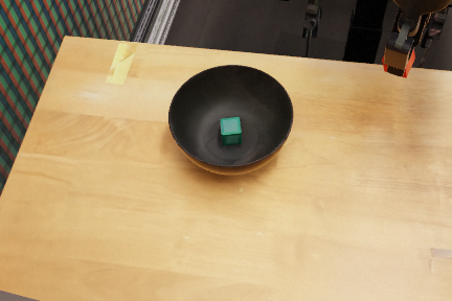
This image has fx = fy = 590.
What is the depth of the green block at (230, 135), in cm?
85.2
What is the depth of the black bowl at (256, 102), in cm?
81.8
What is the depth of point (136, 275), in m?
0.76
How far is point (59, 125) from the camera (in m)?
0.89
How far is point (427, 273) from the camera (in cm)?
74.7
